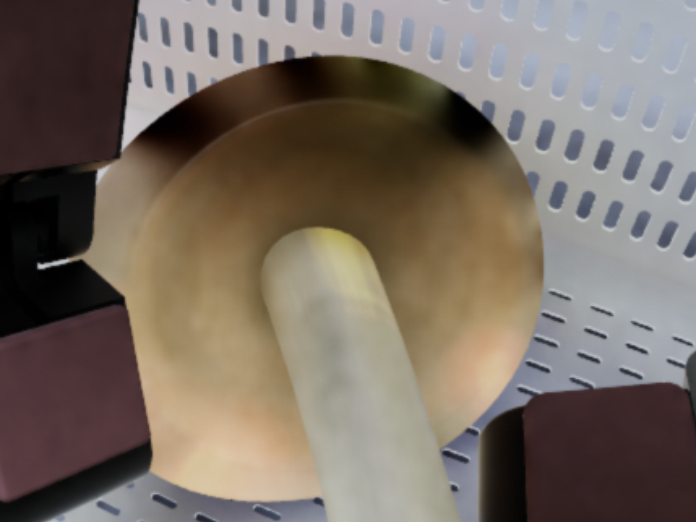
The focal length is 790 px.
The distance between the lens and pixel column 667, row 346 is 200 millimeters.
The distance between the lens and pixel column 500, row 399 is 193 millimeters.
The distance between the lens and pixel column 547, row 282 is 210 millimeters.
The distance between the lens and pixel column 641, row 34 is 270 millimeters.
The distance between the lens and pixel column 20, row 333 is 87 millimeters.
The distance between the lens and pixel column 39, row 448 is 86 millimeters.
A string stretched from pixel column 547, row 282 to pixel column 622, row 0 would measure 80 millimeters.
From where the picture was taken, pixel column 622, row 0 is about 161 millimeters away.
